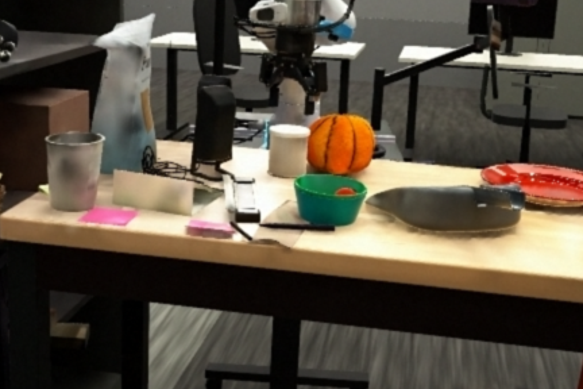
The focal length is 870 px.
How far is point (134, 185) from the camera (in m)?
1.43
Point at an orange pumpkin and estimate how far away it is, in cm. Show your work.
Location: (344, 138)
Endpoints: (340, 114), (340, 173)
Apparent size = 173 − 114 = 59 px
Real size ≈ 11.8 cm
Distance = focal length × real size / apparent size = 870 × 11.8 / 59 = 174.0 cm
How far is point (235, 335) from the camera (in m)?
3.29
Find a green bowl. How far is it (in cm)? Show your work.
Location: (316, 195)
Endpoints: (295, 195), (362, 204)
Apparent size = √((362 − 295)² + (204 − 195)²) = 68 px
Real size ≈ 10.8 cm
Distance = focal length × real size / apparent size = 870 × 10.8 / 68 = 138.2 cm
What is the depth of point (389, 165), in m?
1.80
